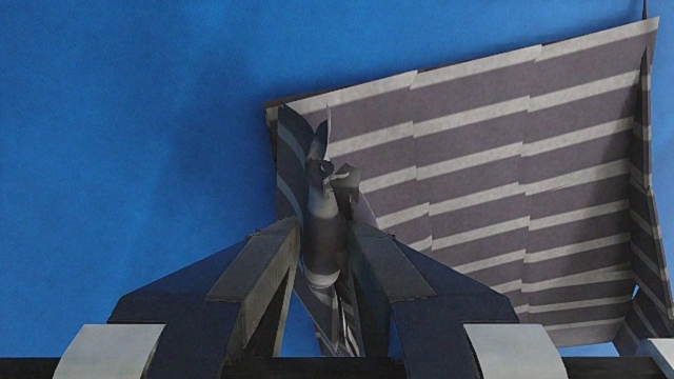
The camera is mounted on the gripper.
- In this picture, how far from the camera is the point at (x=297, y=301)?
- roughly 285mm
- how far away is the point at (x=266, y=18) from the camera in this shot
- roughly 194mm
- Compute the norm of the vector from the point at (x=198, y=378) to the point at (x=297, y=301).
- roughly 219mm
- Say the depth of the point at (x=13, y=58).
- roughly 182mm
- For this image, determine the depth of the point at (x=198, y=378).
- roughly 71mm
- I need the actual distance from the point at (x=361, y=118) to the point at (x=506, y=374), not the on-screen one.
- roughly 158mm
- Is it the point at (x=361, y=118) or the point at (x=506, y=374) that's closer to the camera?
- the point at (x=506, y=374)
